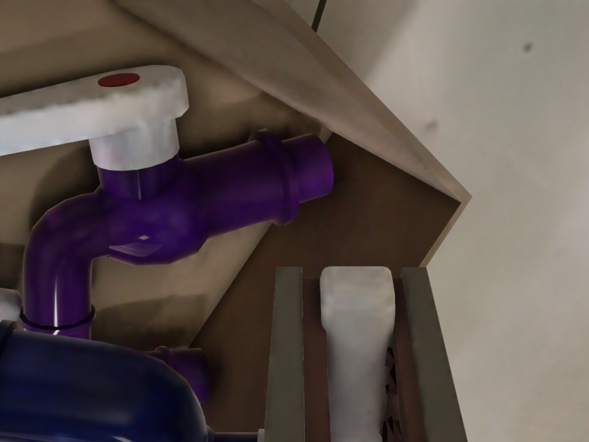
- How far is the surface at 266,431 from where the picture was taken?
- It's 0.085 m away.
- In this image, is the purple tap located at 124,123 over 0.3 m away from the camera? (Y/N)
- N
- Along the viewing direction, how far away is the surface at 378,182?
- 0.208 m, roughly.
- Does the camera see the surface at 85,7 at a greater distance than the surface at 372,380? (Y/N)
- Y
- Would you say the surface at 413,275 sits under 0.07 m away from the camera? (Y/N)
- N
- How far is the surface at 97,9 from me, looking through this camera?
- It's 0.180 m away.
